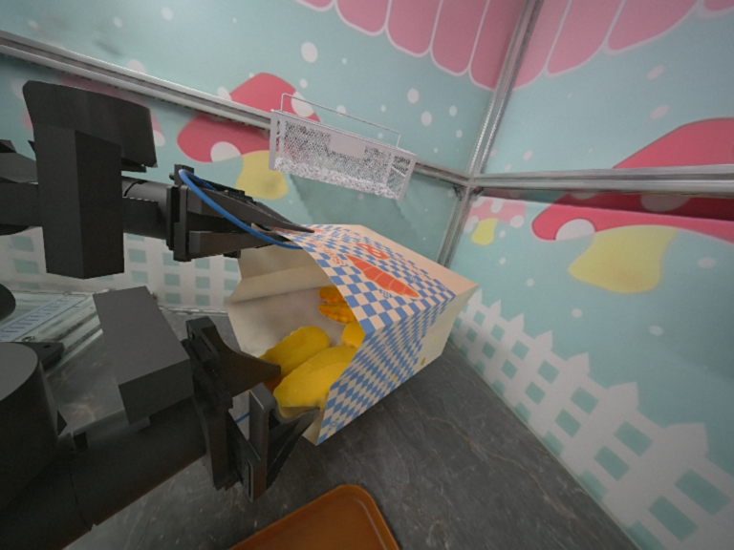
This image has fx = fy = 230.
Measure the white wire basket @ [353, 149] to the spot at [230, 274], straight line. Use cm. Round it.
Approx. 42 centimeters
Distance between the spot at [331, 431] and the spot at [715, 369] please
Use cm. Round it.
Approx. 44 centimeters
What's the z-distance of the white wire basket @ [353, 149] from the camera (cm)? Round it.
Approx. 39 centimeters
What's the depth to the spot at [331, 431] (cm)? Round it.
Approx. 24 centimeters
How far back from the lens is the spot at [283, 521] (cm)? Round it.
Approx. 22 centimeters
